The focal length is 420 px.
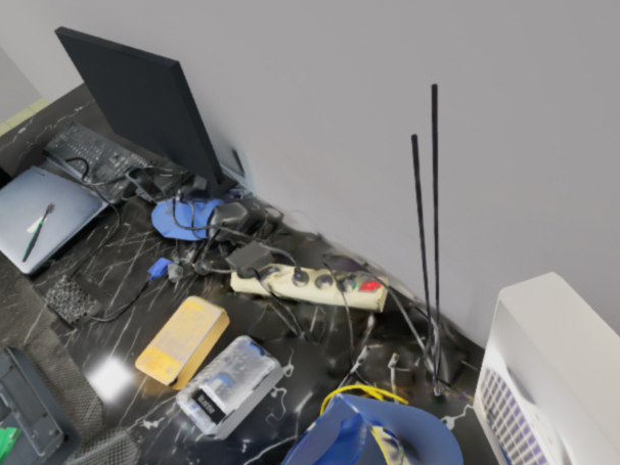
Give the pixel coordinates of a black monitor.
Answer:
(144,109)

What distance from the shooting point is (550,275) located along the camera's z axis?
38.3cm

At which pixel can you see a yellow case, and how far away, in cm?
[174, 340], 79.5 cm

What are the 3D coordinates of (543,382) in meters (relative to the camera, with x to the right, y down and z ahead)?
(0.196, 0.126, 0.352)

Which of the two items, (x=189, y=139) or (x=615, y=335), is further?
(x=189, y=139)

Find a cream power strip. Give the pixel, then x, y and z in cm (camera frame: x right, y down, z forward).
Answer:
(284, 281), at (-4.9, 9.6, 82.2)

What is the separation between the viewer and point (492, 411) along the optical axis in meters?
0.53

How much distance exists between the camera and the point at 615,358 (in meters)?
0.32

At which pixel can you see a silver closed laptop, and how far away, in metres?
(27, 193), 1.193 metres

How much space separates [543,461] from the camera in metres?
0.41

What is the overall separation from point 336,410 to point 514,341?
1.025 feet

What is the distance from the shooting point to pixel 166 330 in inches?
32.00

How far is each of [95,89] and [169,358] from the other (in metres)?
0.72

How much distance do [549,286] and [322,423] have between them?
1.237 feet

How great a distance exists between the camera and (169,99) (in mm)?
845

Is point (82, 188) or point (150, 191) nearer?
point (150, 191)

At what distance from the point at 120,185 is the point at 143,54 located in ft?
1.41

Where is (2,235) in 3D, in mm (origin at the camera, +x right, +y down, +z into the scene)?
(-814, 8, 1111)

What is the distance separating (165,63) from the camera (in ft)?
2.54

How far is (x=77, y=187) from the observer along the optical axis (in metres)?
1.17

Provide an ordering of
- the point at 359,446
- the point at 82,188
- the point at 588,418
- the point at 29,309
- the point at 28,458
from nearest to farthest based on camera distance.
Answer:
the point at 588,418 < the point at 359,446 < the point at 28,458 < the point at 29,309 < the point at 82,188
